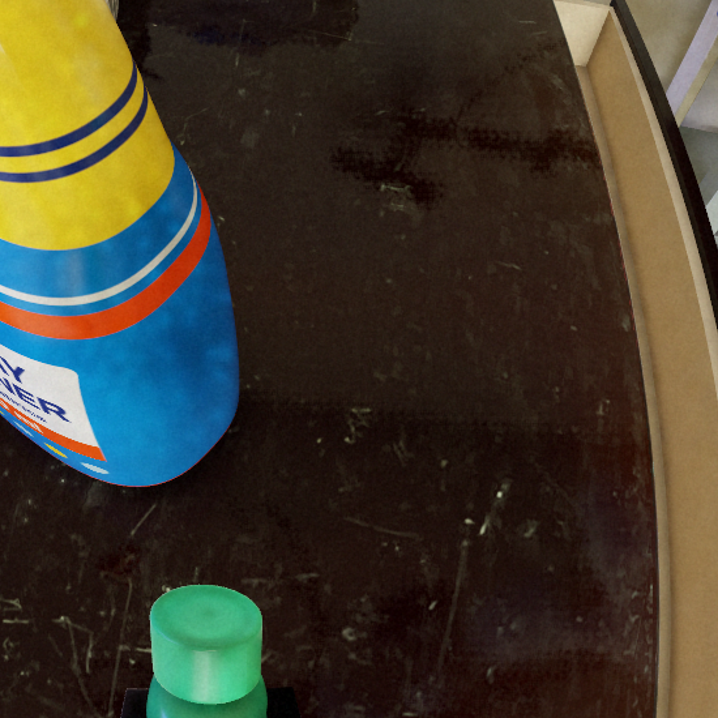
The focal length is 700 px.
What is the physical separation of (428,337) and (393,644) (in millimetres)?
128

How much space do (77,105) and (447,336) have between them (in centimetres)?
21.6

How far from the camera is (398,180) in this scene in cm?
34.2

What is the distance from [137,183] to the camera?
13.5 cm

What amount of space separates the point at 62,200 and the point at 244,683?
3.98 inches

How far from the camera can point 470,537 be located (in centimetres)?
27.0

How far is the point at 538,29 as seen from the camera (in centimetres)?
41.9

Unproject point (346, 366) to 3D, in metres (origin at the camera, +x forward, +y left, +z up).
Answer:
(0.294, 0.005, -0.003)

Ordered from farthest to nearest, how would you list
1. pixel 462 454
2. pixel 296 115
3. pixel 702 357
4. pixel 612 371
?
1. pixel 702 357
2. pixel 296 115
3. pixel 612 371
4. pixel 462 454

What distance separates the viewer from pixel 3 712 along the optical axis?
21.0 cm

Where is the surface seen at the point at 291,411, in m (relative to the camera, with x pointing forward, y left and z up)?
(0.281, 0.026, -0.021)

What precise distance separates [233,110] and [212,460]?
0.619 ft

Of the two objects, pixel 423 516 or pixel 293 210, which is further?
pixel 293 210

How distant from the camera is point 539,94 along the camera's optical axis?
0.388 meters

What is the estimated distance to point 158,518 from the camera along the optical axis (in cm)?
25.3

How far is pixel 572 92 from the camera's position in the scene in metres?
0.394

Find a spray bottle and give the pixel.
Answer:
[17, 102]

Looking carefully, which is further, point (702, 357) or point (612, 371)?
point (702, 357)
